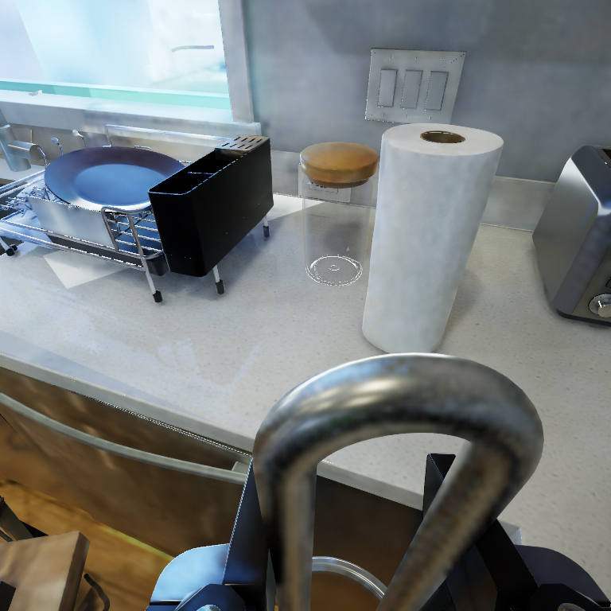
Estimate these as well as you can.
[request] Compute the depth of the dish rack located at (76,224) in camera coordinates.
[reply] 576mm.
[request] Along the viewing direction, how far away is the cutlery caddy located at (184,219)?
[reply] 497mm.
[request] How far from the camera would you say the glass jar located at (334,263) is?
[reply] 618mm.
